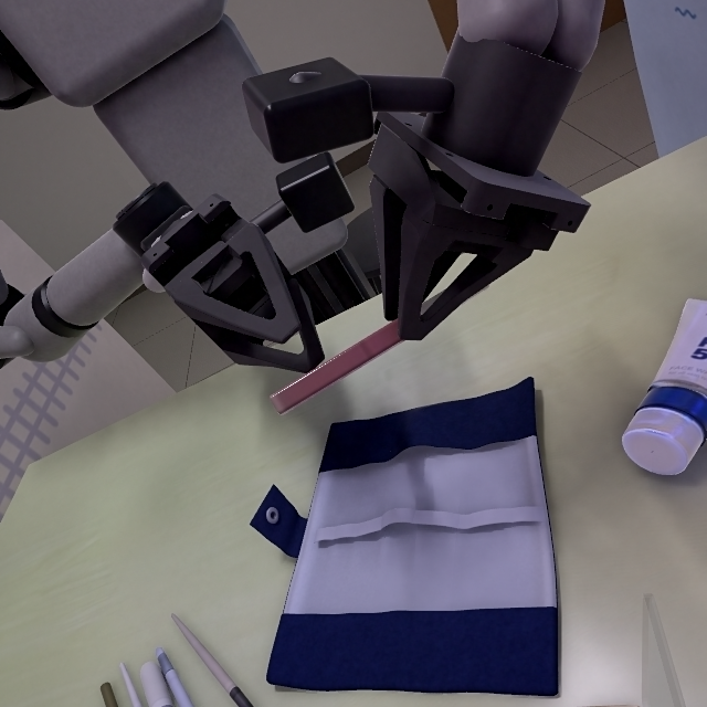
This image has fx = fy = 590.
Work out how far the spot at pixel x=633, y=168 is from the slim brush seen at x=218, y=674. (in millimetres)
1998
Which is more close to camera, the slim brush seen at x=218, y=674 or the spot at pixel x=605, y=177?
slim brush seen at x=218, y=674
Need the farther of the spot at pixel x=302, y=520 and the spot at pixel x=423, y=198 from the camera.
spot at pixel x=302, y=520
